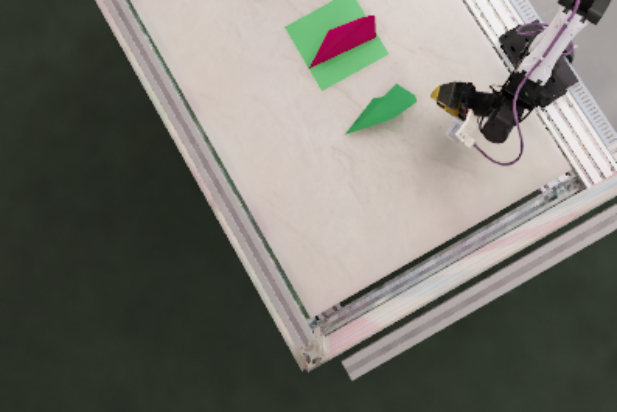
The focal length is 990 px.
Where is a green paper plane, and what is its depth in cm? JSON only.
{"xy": [398, 94], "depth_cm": 237.7}
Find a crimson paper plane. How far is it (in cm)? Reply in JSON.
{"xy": [331, 42], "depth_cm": 239.3}
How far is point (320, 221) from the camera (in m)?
2.38
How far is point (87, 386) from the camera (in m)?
3.11
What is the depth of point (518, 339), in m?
3.01
